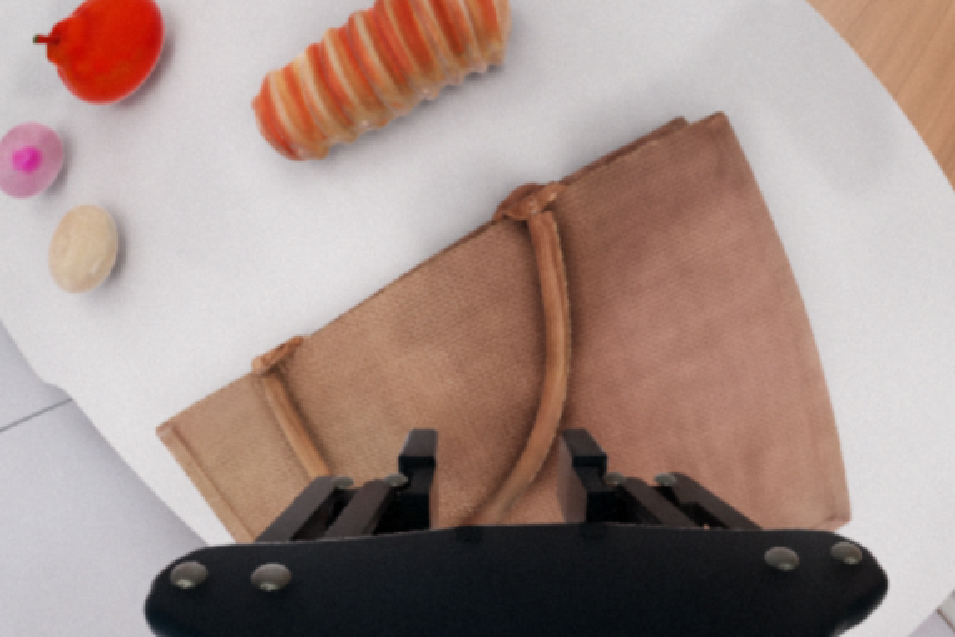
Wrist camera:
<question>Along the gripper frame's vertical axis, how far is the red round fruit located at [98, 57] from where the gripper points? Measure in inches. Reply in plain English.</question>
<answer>For the arm to point straight at the red round fruit located at [98, 57], its up/down shift in the tool frame is 7.8 inches up.</answer>
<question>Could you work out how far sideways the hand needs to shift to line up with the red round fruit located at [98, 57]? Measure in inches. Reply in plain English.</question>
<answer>I'd say 9.3 inches left.</answer>
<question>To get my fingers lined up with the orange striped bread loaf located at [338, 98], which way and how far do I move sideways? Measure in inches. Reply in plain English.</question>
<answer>Best guess: 2.7 inches left.</answer>
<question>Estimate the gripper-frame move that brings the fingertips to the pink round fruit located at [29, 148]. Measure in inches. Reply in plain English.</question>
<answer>Head 13.1 inches left, 6.4 inches up and 5.5 inches forward.</answer>
